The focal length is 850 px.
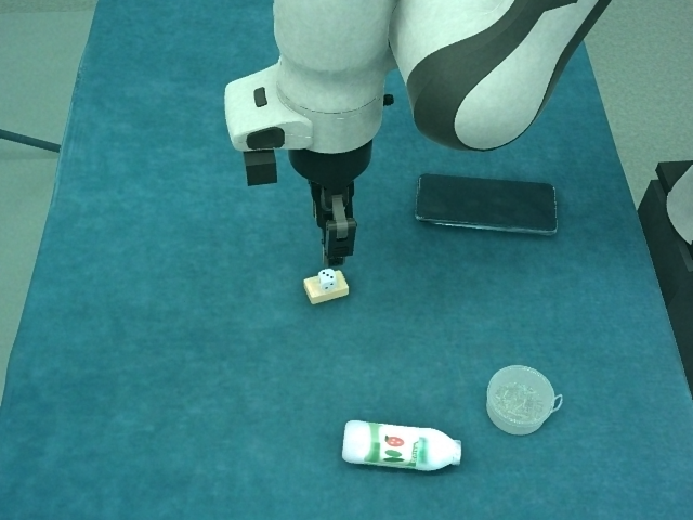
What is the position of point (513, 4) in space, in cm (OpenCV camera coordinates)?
(10.7, -16.3, 54.4)

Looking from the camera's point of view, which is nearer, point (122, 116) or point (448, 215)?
point (448, 215)

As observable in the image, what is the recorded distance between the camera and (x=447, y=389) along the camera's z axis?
0.859 m

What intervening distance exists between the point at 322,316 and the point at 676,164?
48.3 cm

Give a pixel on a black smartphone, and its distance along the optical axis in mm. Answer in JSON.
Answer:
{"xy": [452, 192], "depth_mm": 1007}

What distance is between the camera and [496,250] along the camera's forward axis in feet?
3.173

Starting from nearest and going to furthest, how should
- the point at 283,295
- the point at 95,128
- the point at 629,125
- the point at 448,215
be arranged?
the point at 283,295 → the point at 448,215 → the point at 95,128 → the point at 629,125

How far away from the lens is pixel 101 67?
1.140 metres

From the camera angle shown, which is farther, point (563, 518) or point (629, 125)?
point (629, 125)

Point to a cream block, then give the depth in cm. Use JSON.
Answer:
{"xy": [316, 297], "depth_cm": 90.7}

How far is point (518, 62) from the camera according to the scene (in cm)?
55.9

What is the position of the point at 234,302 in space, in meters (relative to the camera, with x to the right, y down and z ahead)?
(-0.121, 0.046, 0.916)

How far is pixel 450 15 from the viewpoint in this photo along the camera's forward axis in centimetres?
58.4

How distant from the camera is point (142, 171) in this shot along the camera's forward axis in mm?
1028

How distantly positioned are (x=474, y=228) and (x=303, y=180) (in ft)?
0.698

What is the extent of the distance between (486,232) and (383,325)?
0.585ft

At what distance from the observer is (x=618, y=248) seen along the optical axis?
0.973m

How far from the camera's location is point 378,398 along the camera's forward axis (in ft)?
2.792

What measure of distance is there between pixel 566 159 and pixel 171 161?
48.8 centimetres
